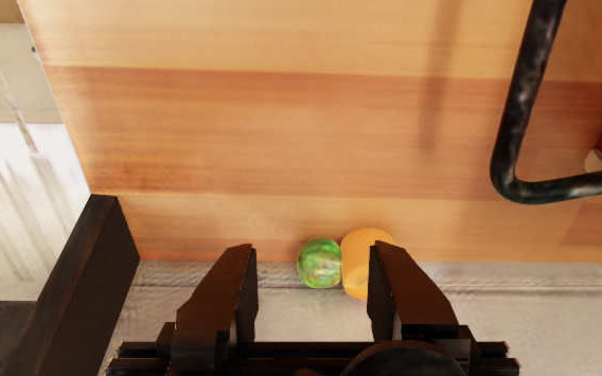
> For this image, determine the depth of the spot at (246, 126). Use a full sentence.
The camera sees the spot at (246, 126) at a depth of 18.3 centimeters.
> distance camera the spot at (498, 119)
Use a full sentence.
In this image, the depth of the spot at (498, 119) is roughly 18.0 centimeters.
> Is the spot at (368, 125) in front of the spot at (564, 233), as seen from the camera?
yes
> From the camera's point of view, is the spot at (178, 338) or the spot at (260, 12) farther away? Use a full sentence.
Looking at the spot at (260, 12) and the spot at (178, 338), the one further back is the spot at (260, 12).
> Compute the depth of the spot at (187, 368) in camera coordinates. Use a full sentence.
From the viewpoint of this photo, the spot at (187, 368) is 10.2 centimeters away.
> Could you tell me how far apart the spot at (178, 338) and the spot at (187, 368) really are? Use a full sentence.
The estimated distance from the spot at (187, 368) to the spot at (178, 338) is 0.7 centimeters.
